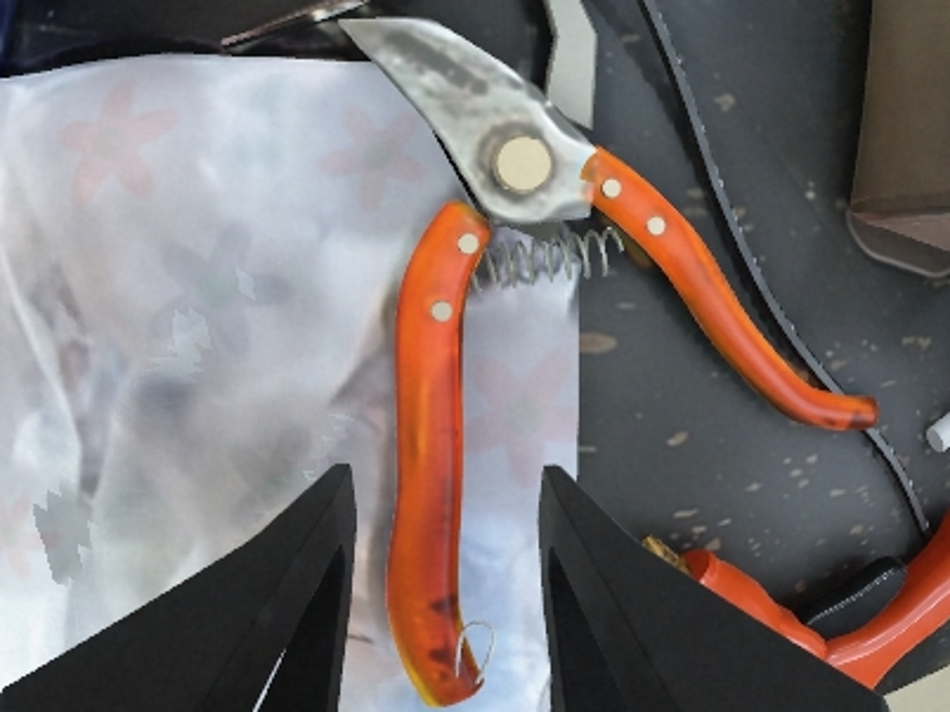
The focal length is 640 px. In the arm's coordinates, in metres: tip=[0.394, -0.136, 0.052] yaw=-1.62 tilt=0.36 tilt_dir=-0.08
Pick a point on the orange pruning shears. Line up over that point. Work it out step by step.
Orange pruning shears: pixel (504, 121)
Where the gripper would land: (447, 427)
Error right in the picture ≈ 0.013 m
Error up in the picture ≈ 0.077 m
Picture right, in the arm's axes = (cos(yaw), sin(yaw)) = (cos(-1.62), sin(-1.62)) = (-0.049, -0.999)
Picture up, in the arm's axes = (-sin(yaw), cos(yaw)) = (0.999, -0.049)
Move = error right × picture right + error up × picture up = 0.013 × (-0.049, -0.999) + 0.077 × (0.999, -0.049) = (0.076, -0.017) m
Target = tip + move = (0.394, -0.136) + (0.076, -0.017) = (0.470, -0.153) m
Length of the move = √(0.076² + (-0.017)²) = 0.078 m
Already lined up (within 0.02 m)? 0.078 ≥ 0.02, so no
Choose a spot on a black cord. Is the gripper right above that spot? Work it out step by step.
Black cord: pixel (792, 339)
Where the gripper would land: (447, 427)
Error right in the picture ≈ 0.104 m
Error up in the picture ≈ 0.019 m
Picture right, in the arm's axes = (cos(yaw), sin(yaw)) = (cos(-1.62), sin(-1.62)) = (-0.049, -0.999)
Picture up, in the arm's axes = (-sin(yaw), cos(yaw)) = (0.999, -0.049)
Move = error right × picture right + error up × picture up = 0.104 × (-0.049, -0.999) + 0.019 × (0.999, -0.049) = (0.014, -0.105) m
Target = tip + move = (0.394, -0.136) + (0.014, -0.105) = (0.408, -0.241) m
Length of the move = √(0.014² + (-0.105)²) = 0.106 m
Lined up (within 0.02 m)? 0.106 ≥ 0.02, so no
